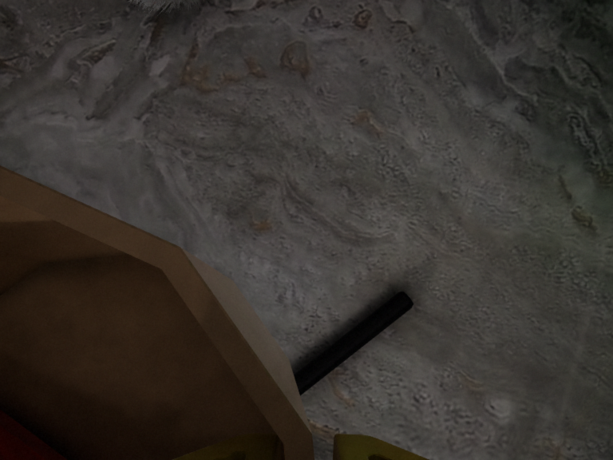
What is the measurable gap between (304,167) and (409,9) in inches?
3.31

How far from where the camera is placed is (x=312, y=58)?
263 millimetres

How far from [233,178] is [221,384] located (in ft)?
0.40

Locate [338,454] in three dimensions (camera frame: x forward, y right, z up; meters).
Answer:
(0.083, 0.004, -0.031)

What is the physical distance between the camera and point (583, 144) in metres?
0.25

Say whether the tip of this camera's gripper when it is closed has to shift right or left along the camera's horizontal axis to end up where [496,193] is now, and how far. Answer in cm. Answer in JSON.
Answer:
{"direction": "right", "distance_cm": 7.9}

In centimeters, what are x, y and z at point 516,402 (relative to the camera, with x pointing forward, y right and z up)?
(23.6, 8.3, -6.8)

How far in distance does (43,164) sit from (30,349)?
135 millimetres

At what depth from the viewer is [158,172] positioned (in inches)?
10.23

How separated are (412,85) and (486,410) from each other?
0.452 feet

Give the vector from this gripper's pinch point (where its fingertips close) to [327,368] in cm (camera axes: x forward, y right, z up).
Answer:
(13.9, 0.8, -1.9)

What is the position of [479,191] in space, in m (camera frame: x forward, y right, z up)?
(0.249, 0.072, 0.016)

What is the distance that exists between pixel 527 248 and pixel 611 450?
0.271ft

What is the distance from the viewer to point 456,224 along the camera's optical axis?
248 mm

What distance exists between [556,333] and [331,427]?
0.318ft

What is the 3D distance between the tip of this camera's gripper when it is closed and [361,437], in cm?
1.3

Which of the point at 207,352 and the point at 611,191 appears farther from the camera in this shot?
the point at 611,191

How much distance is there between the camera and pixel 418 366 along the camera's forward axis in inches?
9.46

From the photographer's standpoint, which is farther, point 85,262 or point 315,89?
point 315,89

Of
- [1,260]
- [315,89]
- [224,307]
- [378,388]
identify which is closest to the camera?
[224,307]

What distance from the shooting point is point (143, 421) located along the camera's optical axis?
150mm

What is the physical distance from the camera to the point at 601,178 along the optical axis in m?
0.25

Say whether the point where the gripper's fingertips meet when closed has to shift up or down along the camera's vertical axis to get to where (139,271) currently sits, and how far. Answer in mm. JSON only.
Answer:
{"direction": "up", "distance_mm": 24}

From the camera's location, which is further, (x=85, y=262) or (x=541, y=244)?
(x=541, y=244)

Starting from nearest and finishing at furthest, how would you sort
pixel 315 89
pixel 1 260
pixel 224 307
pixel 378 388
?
pixel 224 307, pixel 1 260, pixel 378 388, pixel 315 89

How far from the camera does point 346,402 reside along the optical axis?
24.0cm

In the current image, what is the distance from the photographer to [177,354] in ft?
0.50
